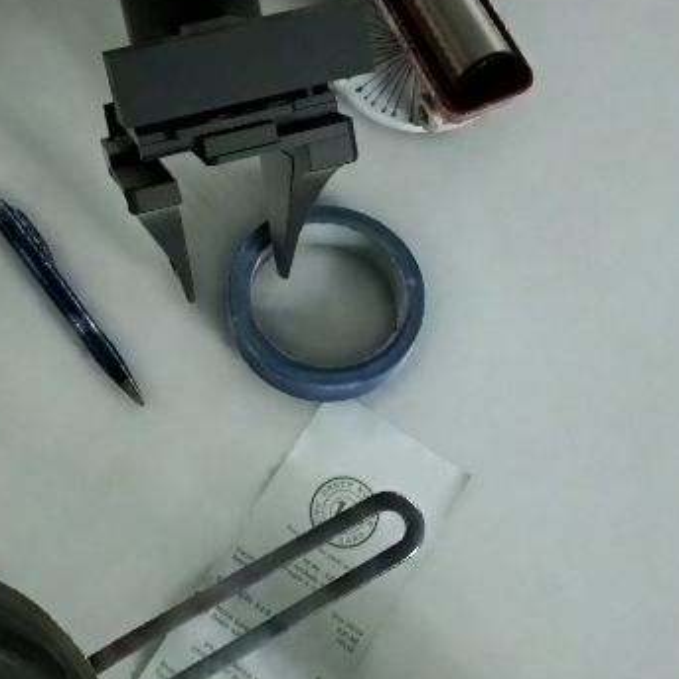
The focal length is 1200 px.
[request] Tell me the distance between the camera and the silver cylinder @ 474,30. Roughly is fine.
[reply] about 0.58m
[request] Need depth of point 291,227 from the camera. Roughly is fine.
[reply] about 0.54m
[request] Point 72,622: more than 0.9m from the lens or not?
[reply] no
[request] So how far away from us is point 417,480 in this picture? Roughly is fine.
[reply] about 0.57m
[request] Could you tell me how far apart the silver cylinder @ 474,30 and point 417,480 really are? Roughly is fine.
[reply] about 0.22m
